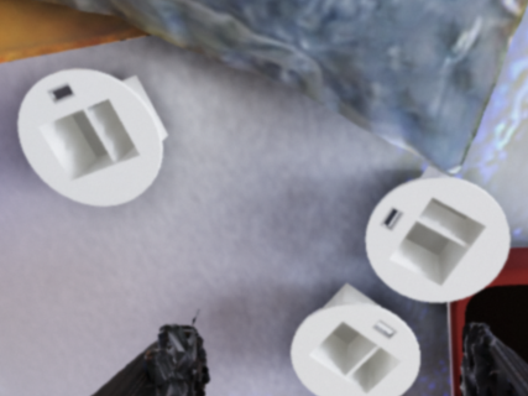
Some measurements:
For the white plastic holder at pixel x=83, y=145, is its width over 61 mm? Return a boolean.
False
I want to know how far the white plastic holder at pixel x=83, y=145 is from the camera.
152 mm.
